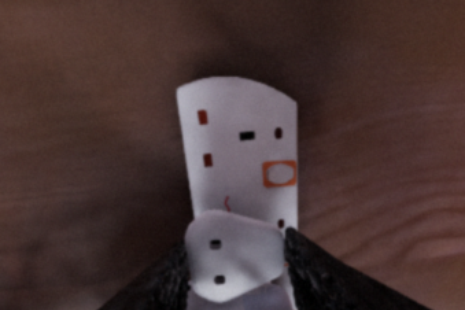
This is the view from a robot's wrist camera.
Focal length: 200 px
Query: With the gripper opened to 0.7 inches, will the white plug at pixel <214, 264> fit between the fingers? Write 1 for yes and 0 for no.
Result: 0
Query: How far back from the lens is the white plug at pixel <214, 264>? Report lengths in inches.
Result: about 3.7 inches
